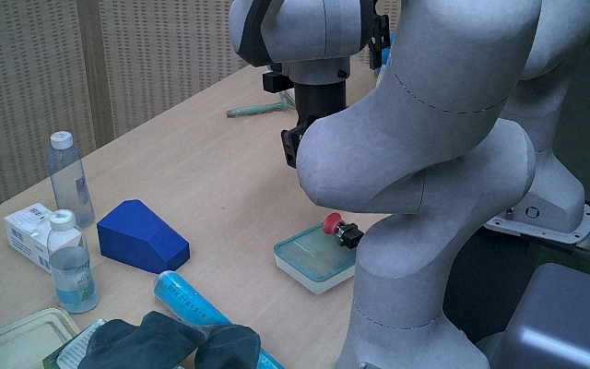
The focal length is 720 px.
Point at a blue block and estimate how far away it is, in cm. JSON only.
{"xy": [155, 238], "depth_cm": 111.2}
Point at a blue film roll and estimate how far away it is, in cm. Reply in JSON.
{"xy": [171, 290], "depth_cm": 103.7}
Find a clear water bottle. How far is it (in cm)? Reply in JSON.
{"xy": [76, 197], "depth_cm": 119.5}
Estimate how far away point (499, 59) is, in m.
0.529
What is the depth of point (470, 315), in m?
1.395
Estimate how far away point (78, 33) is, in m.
2.148
